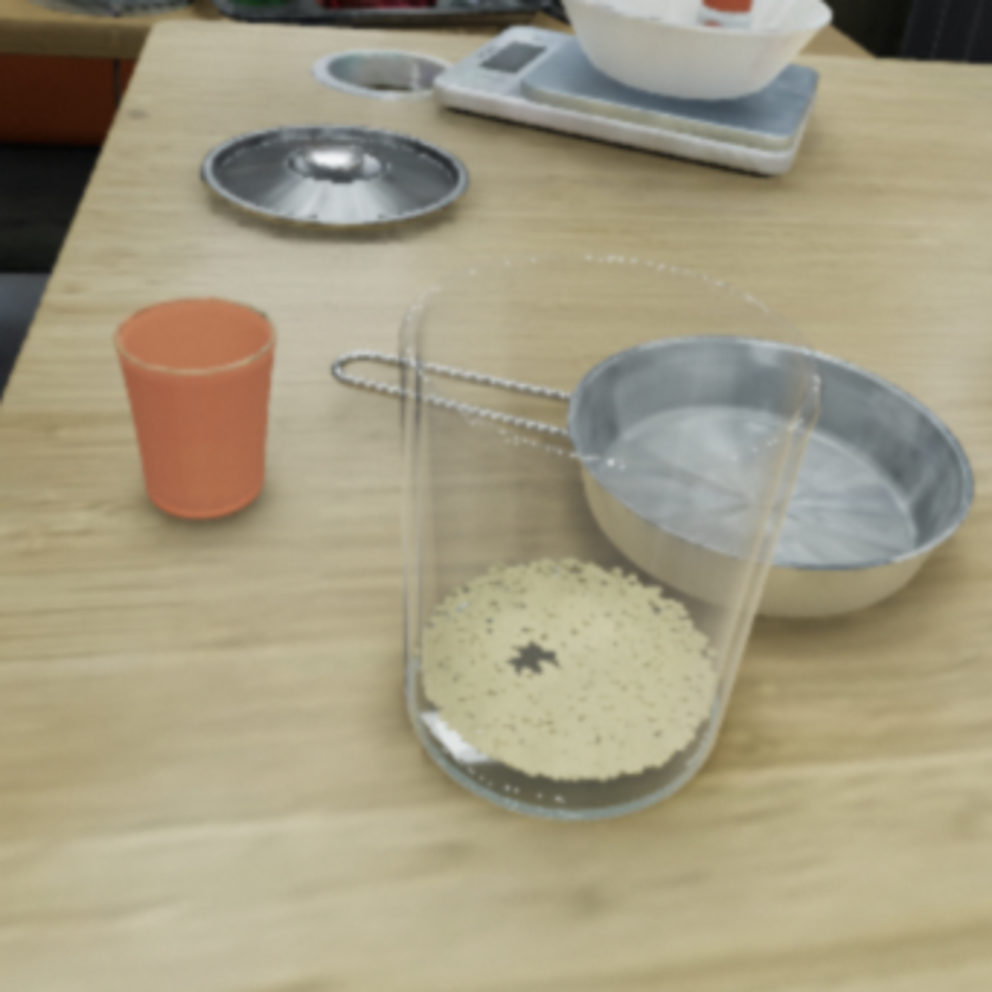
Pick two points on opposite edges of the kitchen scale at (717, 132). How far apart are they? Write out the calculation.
Real size ~ 20.3 cm
Edge pixels: (439, 72), (805, 125)
Size in pixels = sqrt((805 - 439)**2 + (125 - 72)**2) = 370 px
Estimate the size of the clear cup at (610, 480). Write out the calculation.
Real size ~ 12.5 cm
Edge pixels: (610, 253), (610, 817)
Size in pixels = 817 - 253 = 564 px
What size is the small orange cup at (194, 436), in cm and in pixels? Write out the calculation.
Real size ~ 6.2 cm
Edge pixels: (194, 296), (194, 517)
Size in pixels = 517 - 296 = 221 px
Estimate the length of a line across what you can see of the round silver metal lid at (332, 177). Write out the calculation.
Real size ~ 11.9 cm
Edge pixels: (200, 177), (467, 177)
Size in pixels = 467 - 200 = 267 px
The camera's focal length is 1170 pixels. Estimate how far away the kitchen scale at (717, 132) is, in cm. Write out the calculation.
Depth = focal length * real size / size in pixels = 1170 * 20.3 / 370 = 64.2 cm
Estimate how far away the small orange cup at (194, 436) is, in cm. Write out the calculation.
Depth = focal length * real size / size in pixels = 1170 * 6.2 / 221 = 32.8 cm
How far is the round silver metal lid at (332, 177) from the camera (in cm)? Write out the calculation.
Depth = focal length * real size / size in pixels = 1170 * 11.9 / 267 = 52.1 cm
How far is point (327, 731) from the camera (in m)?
0.27
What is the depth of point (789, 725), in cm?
28.8
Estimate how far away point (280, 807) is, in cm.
25.1
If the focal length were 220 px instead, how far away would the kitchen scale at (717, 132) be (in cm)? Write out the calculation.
Depth = focal length * real size / size in pixels = 220 * 20.3 / 370 = 12.1 cm
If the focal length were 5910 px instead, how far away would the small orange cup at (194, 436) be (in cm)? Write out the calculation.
Depth = focal length * real size / size in pixels = 5910 * 6.2 / 221 = 165.8 cm
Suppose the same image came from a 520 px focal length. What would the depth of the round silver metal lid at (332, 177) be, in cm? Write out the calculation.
Depth = focal length * real size / size in pixels = 520 * 11.9 / 267 = 23.2 cm
